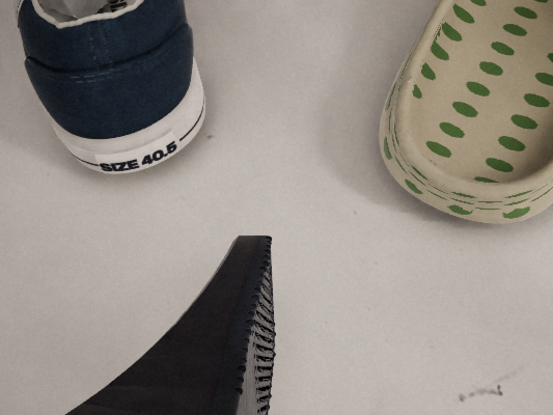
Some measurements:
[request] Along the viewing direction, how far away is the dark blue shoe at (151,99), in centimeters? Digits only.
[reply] 23.7
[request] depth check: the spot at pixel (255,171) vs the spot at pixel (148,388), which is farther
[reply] spot at pixel (255,171)
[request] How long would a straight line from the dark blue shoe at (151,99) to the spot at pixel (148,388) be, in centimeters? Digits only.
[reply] 18.2
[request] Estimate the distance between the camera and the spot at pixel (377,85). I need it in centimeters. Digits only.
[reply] 28.9
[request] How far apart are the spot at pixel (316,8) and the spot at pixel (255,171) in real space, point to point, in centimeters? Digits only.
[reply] 10.4
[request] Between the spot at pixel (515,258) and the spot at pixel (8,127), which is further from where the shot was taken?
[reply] spot at pixel (8,127)
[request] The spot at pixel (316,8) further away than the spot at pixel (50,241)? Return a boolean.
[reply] True
